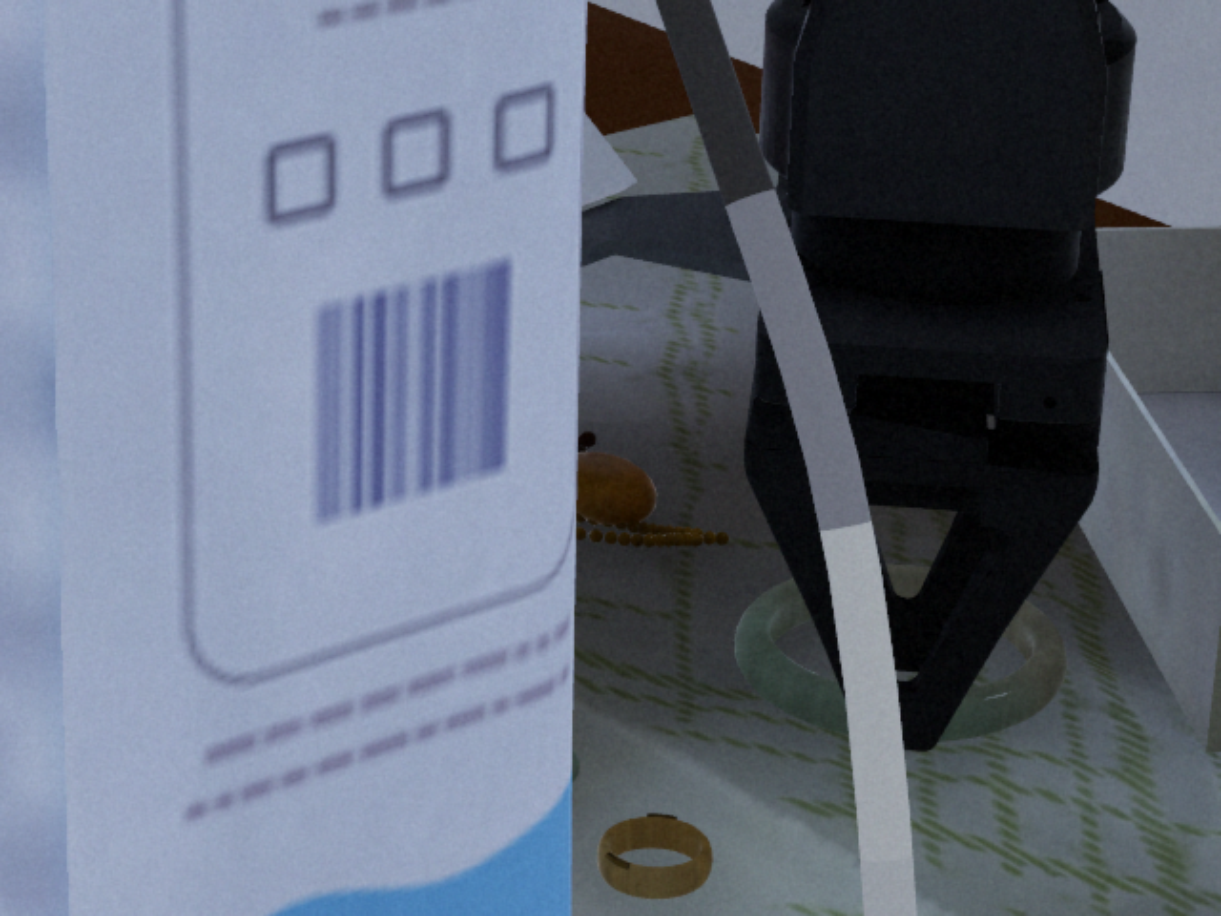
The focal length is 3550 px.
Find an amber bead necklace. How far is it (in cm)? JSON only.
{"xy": [600, 483], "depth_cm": 83.1}
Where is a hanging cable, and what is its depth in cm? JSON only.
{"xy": [712, 105], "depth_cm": 37.3}
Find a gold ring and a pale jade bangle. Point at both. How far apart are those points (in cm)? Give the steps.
Gold ring: pixel (695, 842), depth: about 69.3 cm
Pale jade bangle: pixel (825, 693), depth: about 74.2 cm
Offset across the image: about 3.8 cm
Depth offset = 74.2 - 69.3 = 4.9 cm
Straight-line distance = sqrt(offset across the image^2 + depth offset^2) = sqrt(3.8^2 + 4.9^2) = 6.2 cm
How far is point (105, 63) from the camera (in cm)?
33.2
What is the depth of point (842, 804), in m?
0.71
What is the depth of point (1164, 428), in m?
0.89
